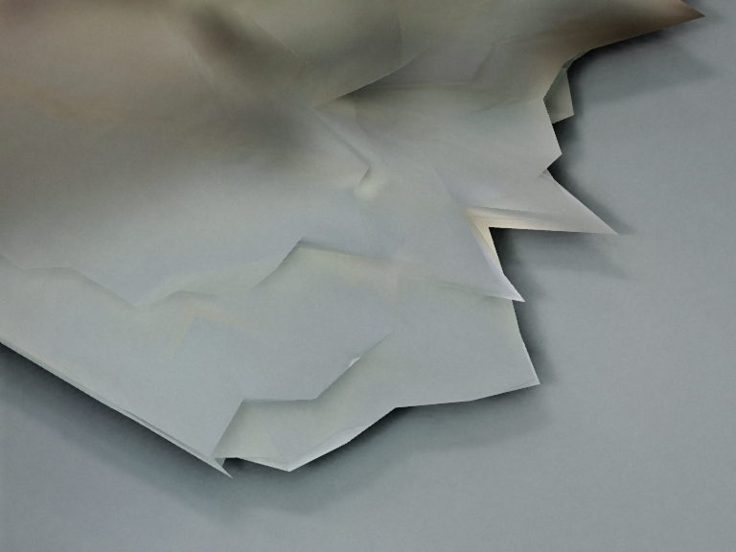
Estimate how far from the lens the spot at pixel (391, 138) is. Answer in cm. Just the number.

39.2

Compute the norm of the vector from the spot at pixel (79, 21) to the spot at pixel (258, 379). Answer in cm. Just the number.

9.1

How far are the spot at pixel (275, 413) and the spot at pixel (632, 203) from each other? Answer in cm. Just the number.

9.0

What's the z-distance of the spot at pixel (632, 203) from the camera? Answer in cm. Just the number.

39.3

